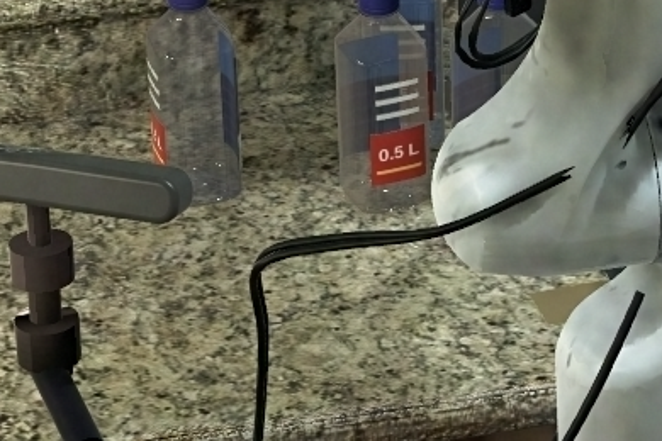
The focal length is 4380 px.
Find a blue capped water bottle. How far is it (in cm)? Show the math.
Location: (377, 119)
Endpoints: (338, 111), (427, 107)
Apparent size = sqrt((427 - 338)^2 + (111 - 107)^2) = 89 px
Physical size: about 6.8 cm
Distance from the camera = focal length * physical size / apparent size = 4380 * 6.8 / 89 = 334.7 cm
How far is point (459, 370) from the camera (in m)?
3.076
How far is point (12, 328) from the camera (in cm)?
313.5
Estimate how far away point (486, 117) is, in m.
2.652
